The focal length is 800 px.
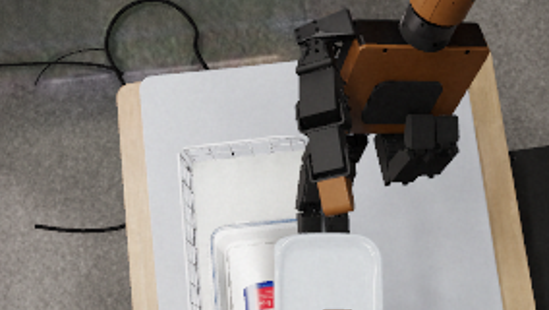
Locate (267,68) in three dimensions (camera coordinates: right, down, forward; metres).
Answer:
(-0.010, -0.134, 1.274)

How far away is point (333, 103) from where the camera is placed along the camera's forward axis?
665 mm

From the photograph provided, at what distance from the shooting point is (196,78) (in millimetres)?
1277

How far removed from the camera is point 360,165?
1219mm

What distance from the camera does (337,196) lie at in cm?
65.8

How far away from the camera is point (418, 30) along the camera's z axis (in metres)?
0.677

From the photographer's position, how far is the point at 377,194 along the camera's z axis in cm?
120.4

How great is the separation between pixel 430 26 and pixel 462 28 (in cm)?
6.6

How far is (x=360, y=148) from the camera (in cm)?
82.0

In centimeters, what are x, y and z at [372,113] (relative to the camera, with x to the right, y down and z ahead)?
(9.1, -3.8, 75.0)

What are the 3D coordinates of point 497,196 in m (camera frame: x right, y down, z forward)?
(0.340, 0.064, 1.209)

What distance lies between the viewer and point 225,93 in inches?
49.88

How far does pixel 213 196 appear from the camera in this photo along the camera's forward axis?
1.012 m
